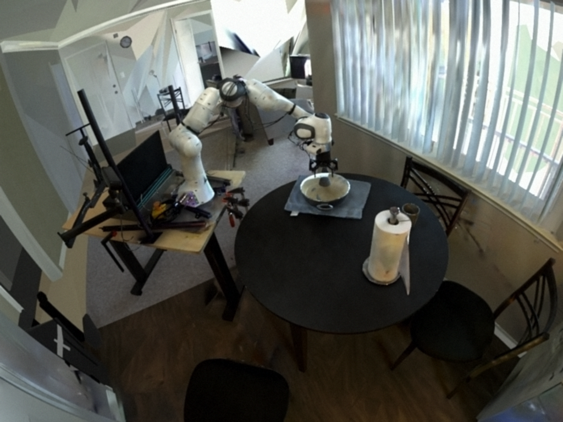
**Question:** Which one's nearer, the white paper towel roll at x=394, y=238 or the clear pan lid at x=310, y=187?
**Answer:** the white paper towel roll

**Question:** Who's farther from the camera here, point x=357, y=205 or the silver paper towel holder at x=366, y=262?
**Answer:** point x=357, y=205

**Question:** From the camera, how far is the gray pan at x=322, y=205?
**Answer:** 1.37 metres

